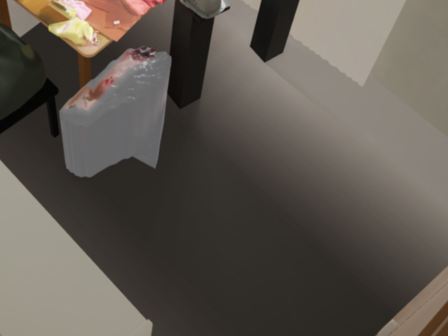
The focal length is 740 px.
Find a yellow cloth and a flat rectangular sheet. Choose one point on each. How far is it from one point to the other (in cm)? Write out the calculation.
Yellow cloth: pixel (72, 27), depth ≈ 337.3 cm
Flat rectangular sheet: pixel (120, 11), depth ≈ 348.7 cm
Difference in the image plane ≈ 22.6 cm
Depth difference = 348.7 - 337.3 = 11.4 cm
Distance = sqrt(difference in the image plane^2 + depth difference^2) = sqrt(22.6^2 + 11.4^2) = 25.3 cm
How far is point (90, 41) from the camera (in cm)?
337.5
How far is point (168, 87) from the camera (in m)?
4.087
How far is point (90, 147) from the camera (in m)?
3.575
